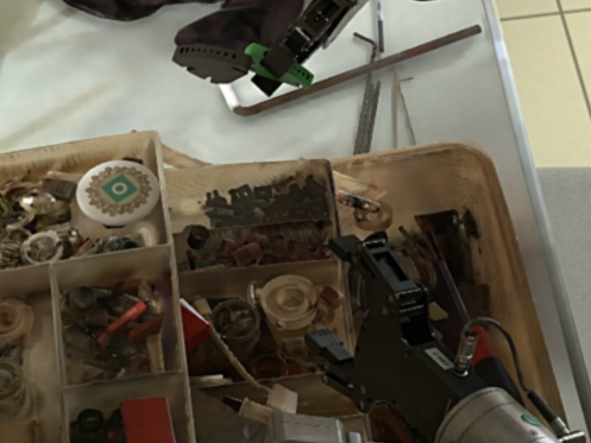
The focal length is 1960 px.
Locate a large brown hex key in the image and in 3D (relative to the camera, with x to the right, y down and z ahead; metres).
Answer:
[450, 38], at (0.135, -0.160, 1.714)

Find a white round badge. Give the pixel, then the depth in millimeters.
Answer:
(127,182), 1402 millimeters

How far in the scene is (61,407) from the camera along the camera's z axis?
1273mm

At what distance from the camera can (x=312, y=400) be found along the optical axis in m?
1.372

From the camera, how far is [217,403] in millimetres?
1333

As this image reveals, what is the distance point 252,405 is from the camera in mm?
1327

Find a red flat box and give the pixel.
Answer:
[144,437]

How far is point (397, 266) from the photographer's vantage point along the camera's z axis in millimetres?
1197

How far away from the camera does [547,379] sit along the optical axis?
1.388 metres

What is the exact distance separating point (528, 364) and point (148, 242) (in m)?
0.290

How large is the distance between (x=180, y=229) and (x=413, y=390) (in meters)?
0.355

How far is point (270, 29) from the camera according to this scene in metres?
1.723

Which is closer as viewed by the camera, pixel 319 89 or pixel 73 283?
pixel 73 283

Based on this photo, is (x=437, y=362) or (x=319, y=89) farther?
(x=319, y=89)

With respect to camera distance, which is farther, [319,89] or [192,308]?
[319,89]

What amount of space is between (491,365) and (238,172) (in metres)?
0.238

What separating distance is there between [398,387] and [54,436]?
0.254 meters

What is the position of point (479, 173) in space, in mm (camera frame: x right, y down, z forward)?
(143, -37, 1517)

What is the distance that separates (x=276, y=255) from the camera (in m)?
1.437

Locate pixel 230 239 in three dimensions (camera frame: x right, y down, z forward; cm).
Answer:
(-4.8, 1.3, 143.8)
